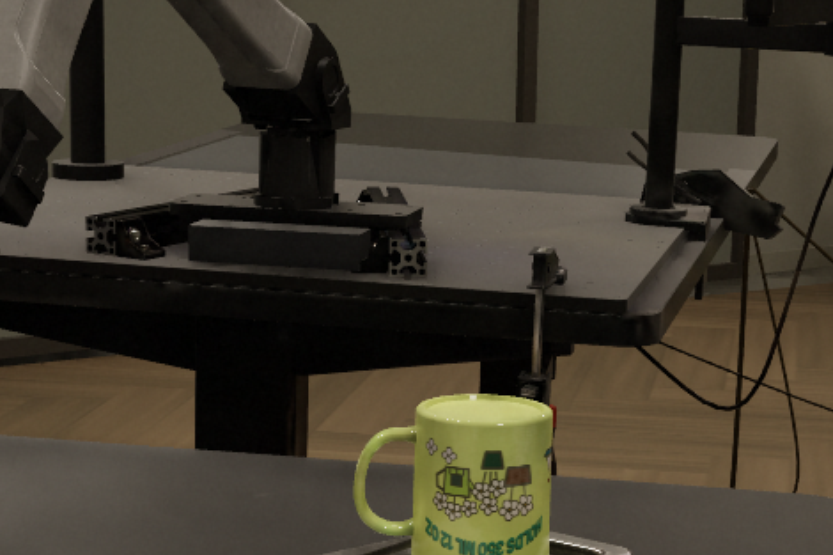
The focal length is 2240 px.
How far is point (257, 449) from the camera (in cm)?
185.6
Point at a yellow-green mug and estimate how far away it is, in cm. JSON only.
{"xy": [461, 488], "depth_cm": 134.4}
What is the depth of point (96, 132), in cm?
225.7
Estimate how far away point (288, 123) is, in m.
1.804
